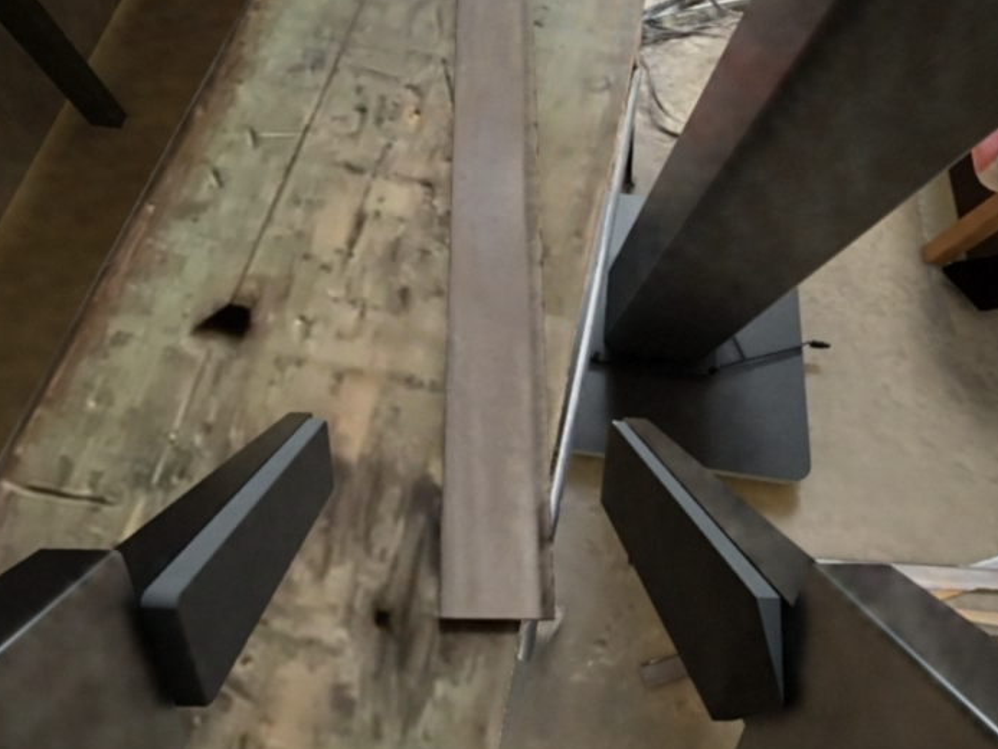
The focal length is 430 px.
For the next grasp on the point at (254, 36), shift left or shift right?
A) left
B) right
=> A
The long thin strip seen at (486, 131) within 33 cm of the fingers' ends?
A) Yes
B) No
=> A
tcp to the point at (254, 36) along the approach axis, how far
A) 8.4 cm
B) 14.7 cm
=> B
